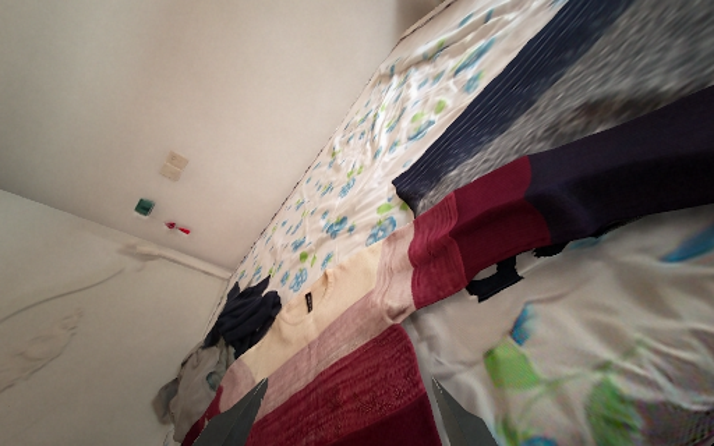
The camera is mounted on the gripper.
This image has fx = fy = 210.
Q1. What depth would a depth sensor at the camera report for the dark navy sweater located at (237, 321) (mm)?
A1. 749

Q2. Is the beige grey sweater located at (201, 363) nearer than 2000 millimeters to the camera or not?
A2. yep

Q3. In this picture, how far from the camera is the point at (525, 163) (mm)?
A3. 246

